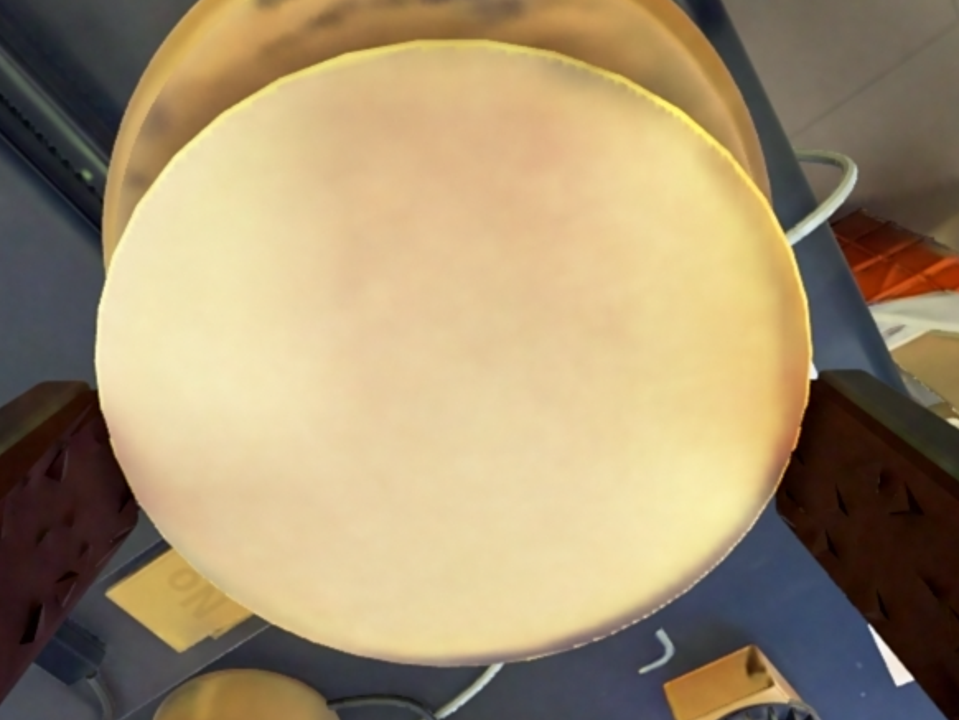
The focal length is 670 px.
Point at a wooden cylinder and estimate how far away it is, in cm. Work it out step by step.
Location: (526, 356)
Edge pixels: (95, 353), (812, 353)
Size in the image = 812 - 95 = 717 px
Actual size ~ 7.0 cm
Distance = focal length * actual size / size in the image = 670 * 7.0 / 717 = 6.5 cm
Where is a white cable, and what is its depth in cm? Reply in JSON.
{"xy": [813, 216], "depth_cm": 19.5}
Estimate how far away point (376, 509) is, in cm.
7.4
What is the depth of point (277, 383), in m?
0.066
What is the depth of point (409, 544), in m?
0.077
